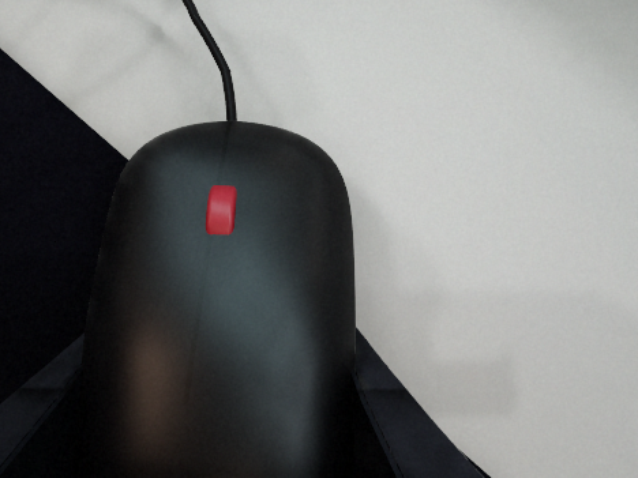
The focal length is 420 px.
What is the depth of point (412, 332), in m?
0.125
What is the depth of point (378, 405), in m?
0.074
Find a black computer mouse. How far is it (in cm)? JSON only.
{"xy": [241, 391], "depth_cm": 7.5}
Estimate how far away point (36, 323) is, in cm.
12.3
